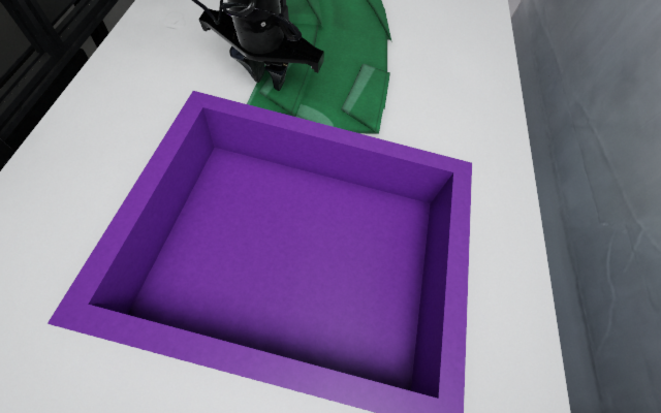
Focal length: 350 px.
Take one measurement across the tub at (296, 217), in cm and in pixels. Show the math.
Physical span ≈ 34.7 cm
Edges: (119, 207), (467, 299)
Span in pixels = √((467 - 119)² + (299 - 207)²) = 360 px
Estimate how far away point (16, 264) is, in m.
0.376
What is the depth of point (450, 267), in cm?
34.5
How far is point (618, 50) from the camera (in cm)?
70.5
